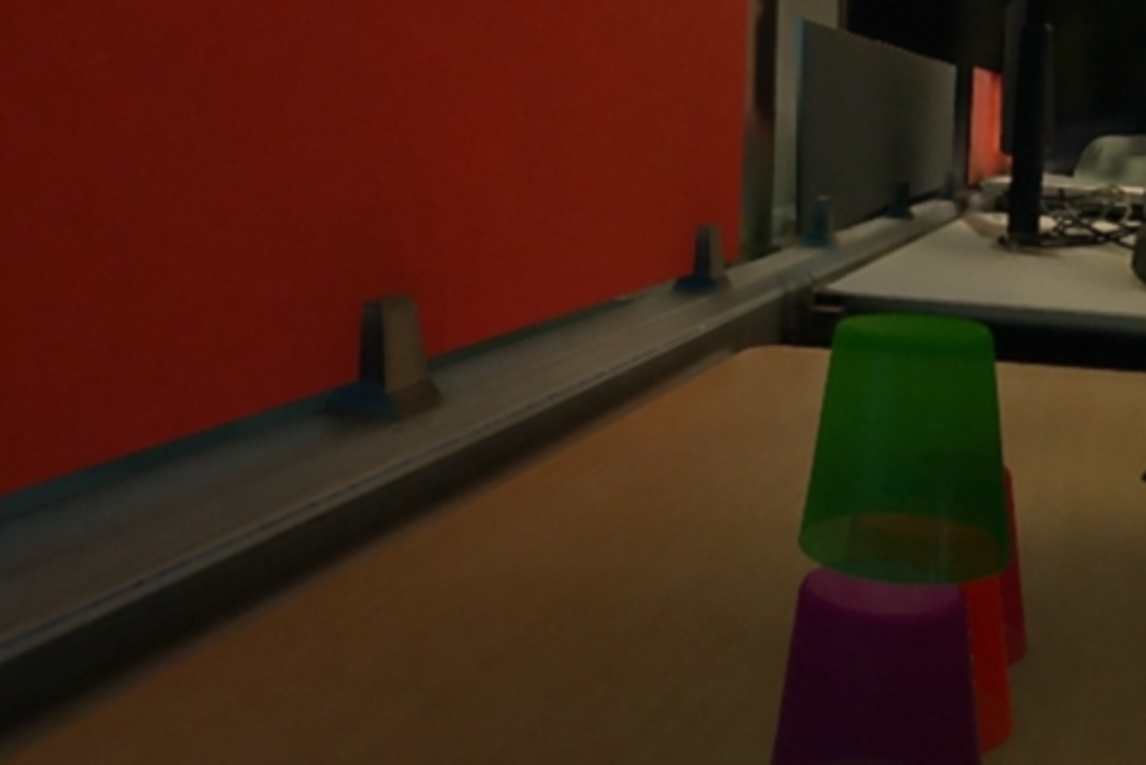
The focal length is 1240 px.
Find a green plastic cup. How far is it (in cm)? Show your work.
Location: (945, 516)
Endpoints: (905, 311), (905, 584)
Size in the image = 584 - 311 = 273 px
Physical size ≈ 10.0 cm
Distance = focal length · physical size / size in the image = 1240 · 10.0 / 273 = 45.4 cm
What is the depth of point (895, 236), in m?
2.276
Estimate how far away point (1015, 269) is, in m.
1.936
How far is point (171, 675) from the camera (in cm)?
52.8
